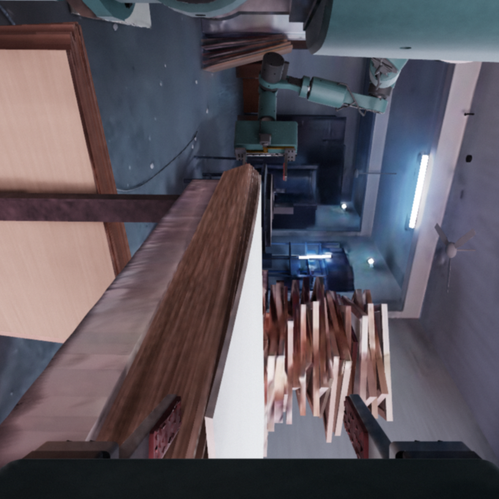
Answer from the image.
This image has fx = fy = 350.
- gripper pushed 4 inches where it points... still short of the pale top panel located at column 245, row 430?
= Yes
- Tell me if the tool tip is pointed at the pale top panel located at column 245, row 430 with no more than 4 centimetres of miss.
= No
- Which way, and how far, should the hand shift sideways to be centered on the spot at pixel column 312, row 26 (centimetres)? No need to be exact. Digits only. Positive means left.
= -3
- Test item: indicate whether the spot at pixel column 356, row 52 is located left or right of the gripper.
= right
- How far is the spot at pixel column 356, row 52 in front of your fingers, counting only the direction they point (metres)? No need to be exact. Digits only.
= 0.08
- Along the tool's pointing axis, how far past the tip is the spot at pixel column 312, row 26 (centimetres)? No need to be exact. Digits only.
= 8
